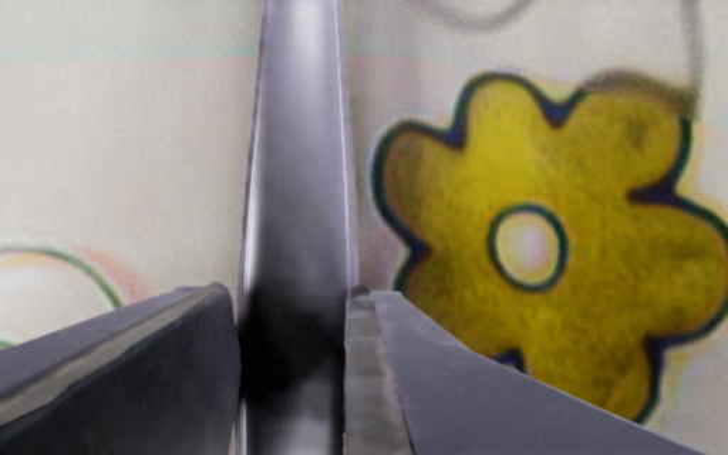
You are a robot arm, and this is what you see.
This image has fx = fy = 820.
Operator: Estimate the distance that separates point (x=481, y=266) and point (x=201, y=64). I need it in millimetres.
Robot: 51 millimetres.
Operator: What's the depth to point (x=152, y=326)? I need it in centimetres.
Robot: 6.4 centimetres.
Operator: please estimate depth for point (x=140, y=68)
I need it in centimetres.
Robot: 12.2 centimetres.
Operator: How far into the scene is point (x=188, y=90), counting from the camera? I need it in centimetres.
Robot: 12.2 centimetres.
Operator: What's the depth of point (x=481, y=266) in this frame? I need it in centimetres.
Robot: 11.5 centimetres.
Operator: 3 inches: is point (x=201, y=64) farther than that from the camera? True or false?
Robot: True.
